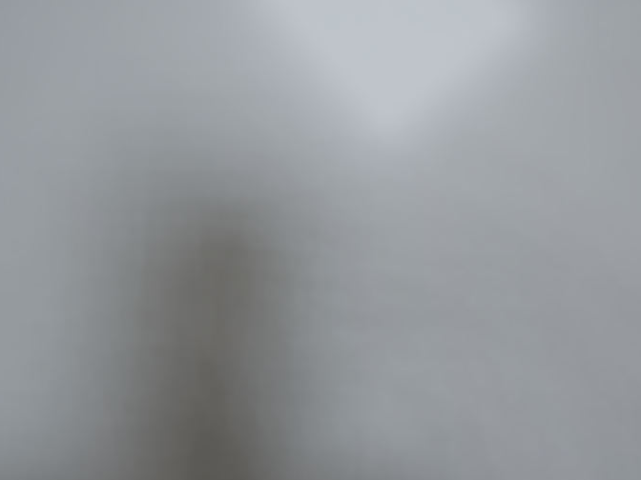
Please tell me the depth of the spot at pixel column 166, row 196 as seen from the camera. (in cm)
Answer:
14.3 cm
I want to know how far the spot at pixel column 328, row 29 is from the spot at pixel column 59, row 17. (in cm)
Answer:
5.9 cm
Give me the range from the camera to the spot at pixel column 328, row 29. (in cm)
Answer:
13.8 cm
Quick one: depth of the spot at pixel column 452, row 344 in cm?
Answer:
15.2 cm
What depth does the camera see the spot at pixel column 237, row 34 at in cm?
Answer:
13.8 cm
